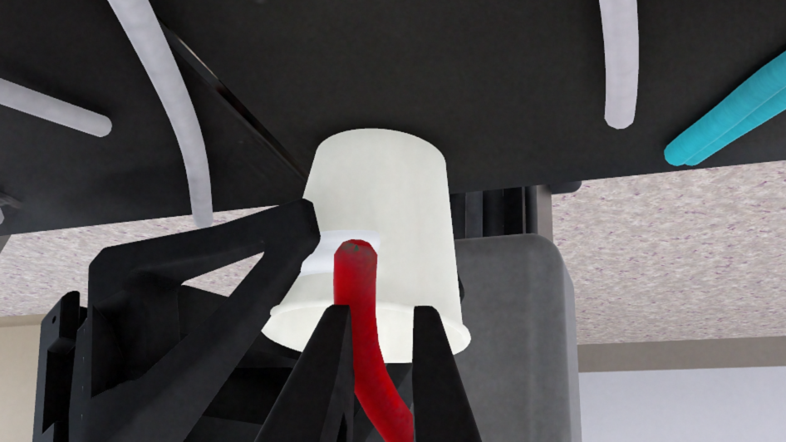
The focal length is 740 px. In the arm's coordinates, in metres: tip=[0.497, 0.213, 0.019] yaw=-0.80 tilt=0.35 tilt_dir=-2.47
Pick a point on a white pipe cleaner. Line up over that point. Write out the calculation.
White pipe cleaner: at (36, 100)
Going straight down, the gripper lands: above the image
Offset right in the image ≈ -0.094 m
Offset up in the image ≈ -0.047 m
Image right, in the arm's axes = (cos(yaw), sin(yaw)) = (cos(-0.80), sin(-0.80)) = (0.697, -0.717)
Image up, in the arm's axes = (-sin(yaw), cos(yaw)) = (0.717, 0.697)
Move = offset right × image right + offset up × image up = -0.094 × (0.697, -0.717) + (-0.047) × (0.717, 0.697) = (-0.099, 0.035) m
Goal = tip + move = (0.497, 0.213) + (-0.099, 0.035) = (0.398, 0.248) m
Length of the move = √((-0.099)² + 0.035²) = 0.105 m
Lined up already (within 0.02 m)? 0.105 ≥ 0.02, so no
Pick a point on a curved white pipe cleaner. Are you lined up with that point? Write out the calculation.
Curved white pipe cleaner: at (134, 21)
Going straight down, the gripper lands: above the image
Offset right in the image ≈ -0.054 m
Offset up in the image ≈ -0.009 m
Image right, in the arm's axes = (cos(yaw), sin(yaw)) = (cos(-0.80), sin(-0.80)) = (0.697, -0.717)
Image up, in the arm's axes = (-sin(yaw), cos(yaw)) = (0.717, 0.697)
Move = offset right × image right + offset up × image up = -0.054 × (0.697, -0.717) + (-0.009) × (0.717, 0.697) = (-0.044, 0.032) m
Goal = tip + move = (0.497, 0.213) + (-0.044, 0.032) = (0.453, 0.245) m
Length of the move = √((-0.044)² + 0.032²) = 0.054 m
Lined up (within 0.02 m)? 0.054 ≥ 0.02, so no
